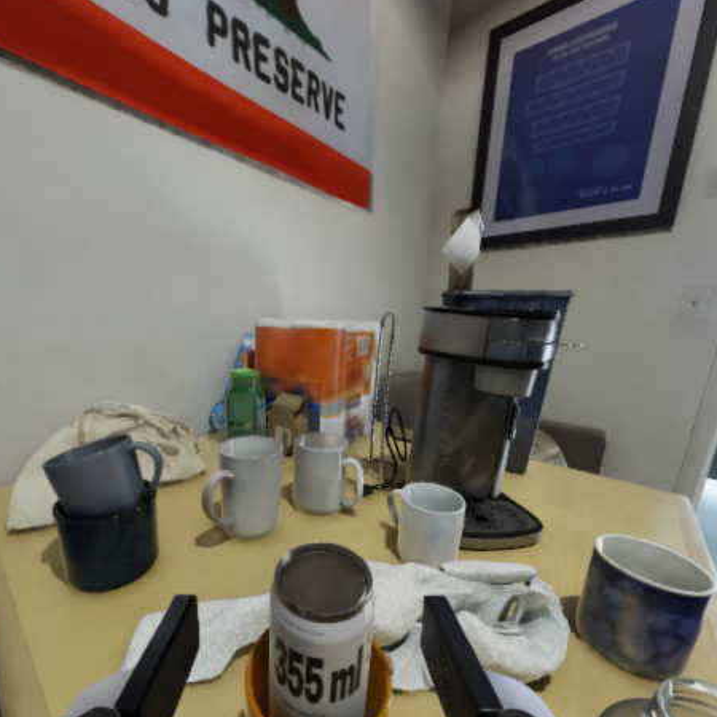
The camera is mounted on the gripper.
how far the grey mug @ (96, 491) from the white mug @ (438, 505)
16.2 in.
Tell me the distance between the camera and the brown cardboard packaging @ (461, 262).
25.9 in.
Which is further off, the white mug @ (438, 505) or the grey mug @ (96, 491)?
The white mug.
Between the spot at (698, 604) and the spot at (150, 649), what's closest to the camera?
The spot at (150, 649).
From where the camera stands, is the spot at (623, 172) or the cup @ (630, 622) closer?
The cup @ (630, 622).
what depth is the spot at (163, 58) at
27.5 in.
